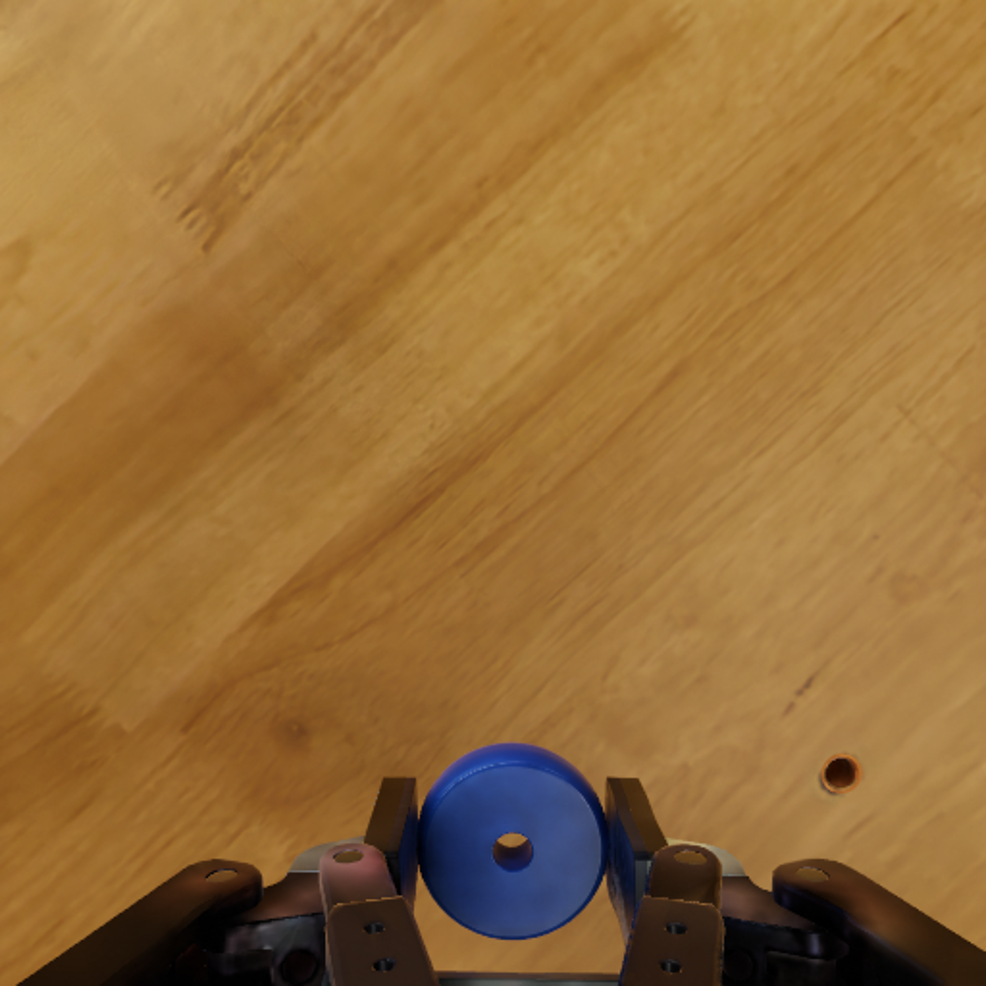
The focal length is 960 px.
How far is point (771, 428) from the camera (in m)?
0.260
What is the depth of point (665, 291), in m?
0.257
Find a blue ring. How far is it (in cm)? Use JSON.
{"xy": [576, 865], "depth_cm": 18.9}
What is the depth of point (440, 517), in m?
0.262
